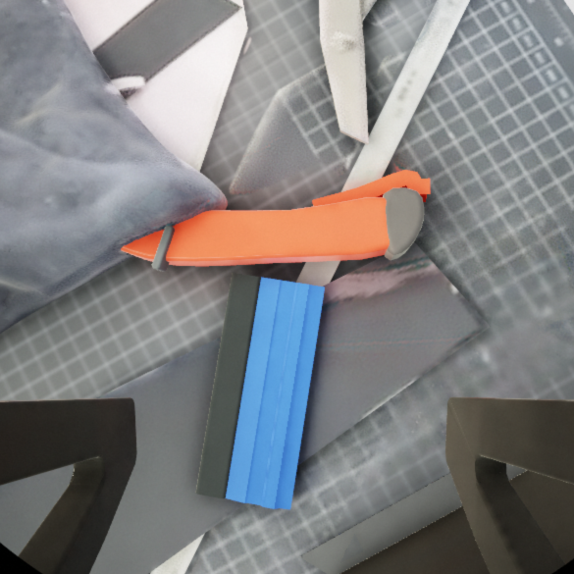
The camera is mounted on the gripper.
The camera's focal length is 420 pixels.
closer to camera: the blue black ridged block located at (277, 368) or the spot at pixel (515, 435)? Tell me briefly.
The spot at pixel (515, 435) is closer.
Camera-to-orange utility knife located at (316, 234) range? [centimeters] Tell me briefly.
Its depth is about 17.6 centimetres.
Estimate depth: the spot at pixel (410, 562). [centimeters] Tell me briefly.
Maybe 16.4 centimetres.
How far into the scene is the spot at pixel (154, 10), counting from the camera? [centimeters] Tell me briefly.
About 20.8 centimetres from the camera.
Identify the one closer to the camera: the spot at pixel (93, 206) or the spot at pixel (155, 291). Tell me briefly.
Pretty sure it's the spot at pixel (93, 206).
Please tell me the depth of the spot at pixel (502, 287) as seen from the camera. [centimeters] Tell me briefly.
Around 18.7 centimetres.
